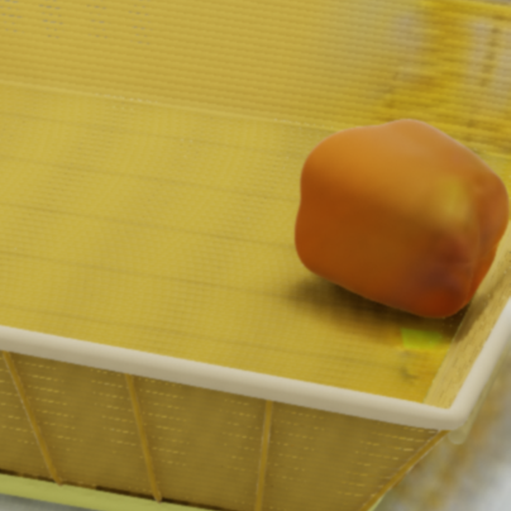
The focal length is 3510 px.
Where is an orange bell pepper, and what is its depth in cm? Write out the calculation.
Location: (381, 196)
Endpoints: (302, 167), (495, 256)
Size in the image = √((495 − 302)² + (256 − 167)²) = 213 px
Actual size ≈ 7.7 cm
Distance from the camera = focal length × actual size / size in the image = 3510 × 7.7 / 213 = 126.9 cm
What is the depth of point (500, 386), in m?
1.259
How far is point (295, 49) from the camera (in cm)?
146.6
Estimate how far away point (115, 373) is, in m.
1.112
